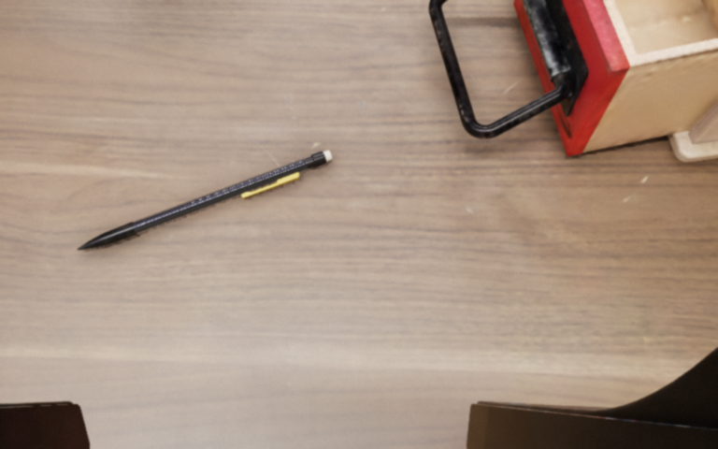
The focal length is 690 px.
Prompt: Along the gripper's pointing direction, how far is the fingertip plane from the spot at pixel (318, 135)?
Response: Roughly 0.293 m

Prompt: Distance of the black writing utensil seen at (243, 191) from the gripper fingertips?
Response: Roughly 0.272 m

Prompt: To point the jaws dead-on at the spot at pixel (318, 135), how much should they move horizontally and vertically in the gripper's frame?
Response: Left: 0.009 m / down: 0.056 m

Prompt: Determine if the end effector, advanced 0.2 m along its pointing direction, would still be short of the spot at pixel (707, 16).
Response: Yes

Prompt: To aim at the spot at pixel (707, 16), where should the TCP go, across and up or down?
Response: Right: 0.235 m / up: 0.003 m

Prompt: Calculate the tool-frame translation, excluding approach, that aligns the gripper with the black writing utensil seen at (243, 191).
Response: Left: 0.050 m / down: 0.076 m

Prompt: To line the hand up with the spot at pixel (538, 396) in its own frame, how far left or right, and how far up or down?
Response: Right: 0.109 m / down: 0.155 m

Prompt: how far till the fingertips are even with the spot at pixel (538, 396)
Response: Roughly 0.176 m

